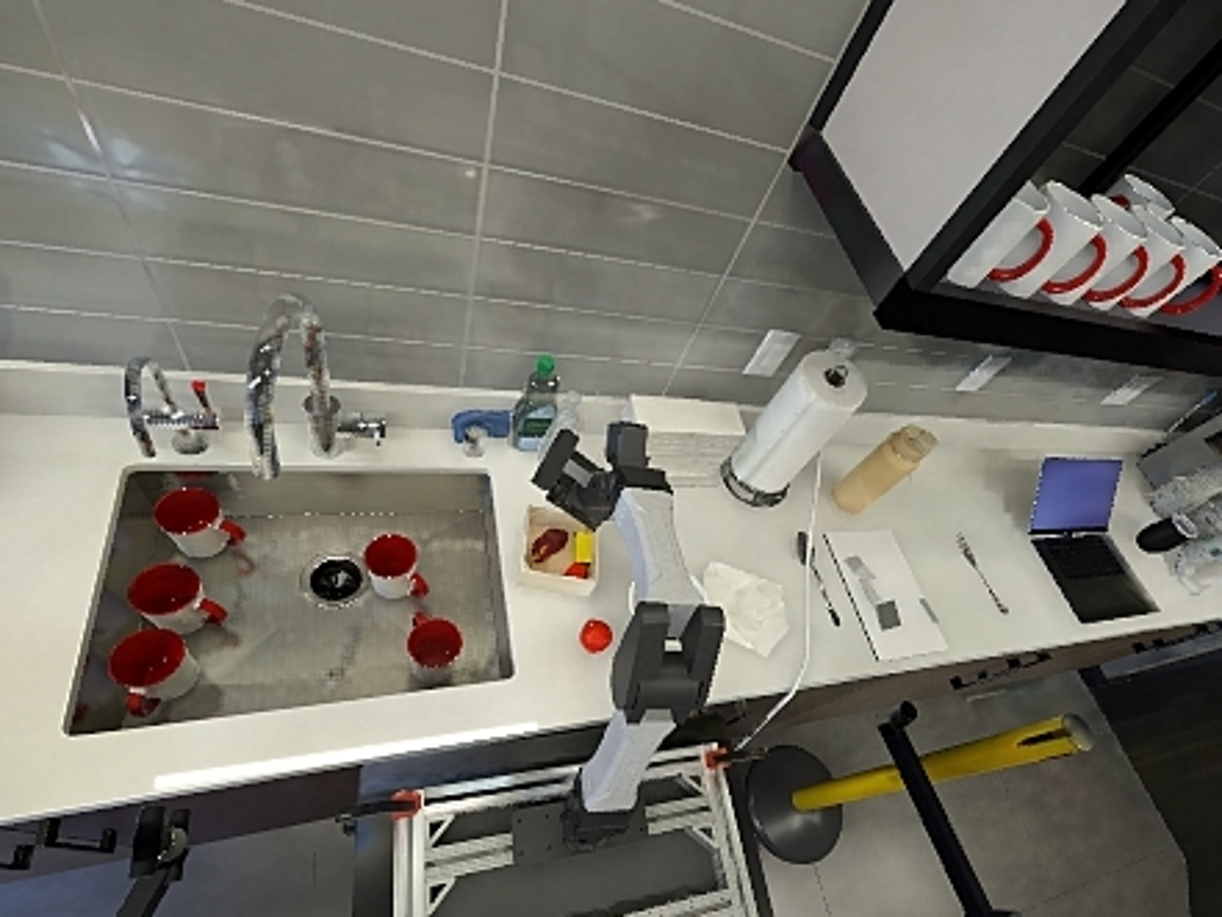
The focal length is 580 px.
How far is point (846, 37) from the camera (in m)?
0.694
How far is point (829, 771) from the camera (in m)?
1.965
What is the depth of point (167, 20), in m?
0.554
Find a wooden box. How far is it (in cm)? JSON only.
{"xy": [552, 569], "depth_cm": 104.1}
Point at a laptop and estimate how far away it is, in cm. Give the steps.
Location: (1084, 580)
Endpoints: (1064, 457), (1106, 620)
Span in the image = √((1106 - 1064)² + (620 - 457)²) = 168 px
Physical span ≈ 43.3 cm
Depth = focal length × physical span / span in the image = 580 × 43.3 / 168 = 149.5 cm
